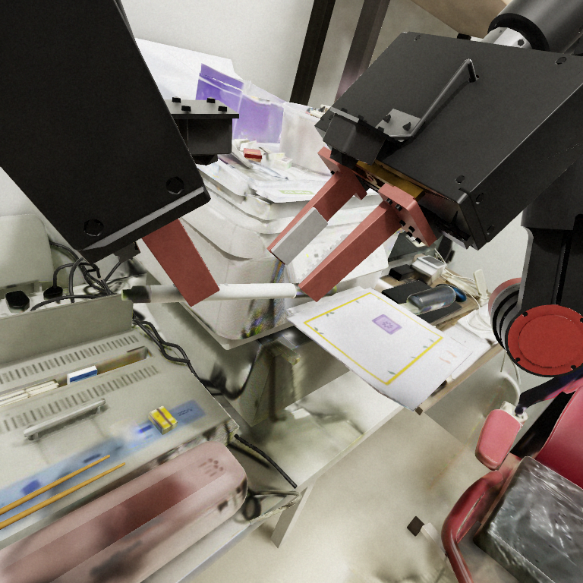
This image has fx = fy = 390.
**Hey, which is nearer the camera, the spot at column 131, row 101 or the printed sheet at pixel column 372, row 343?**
the spot at column 131, row 101

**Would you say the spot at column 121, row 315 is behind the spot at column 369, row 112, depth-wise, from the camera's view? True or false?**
true

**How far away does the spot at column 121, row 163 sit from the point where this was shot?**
around 11 cm

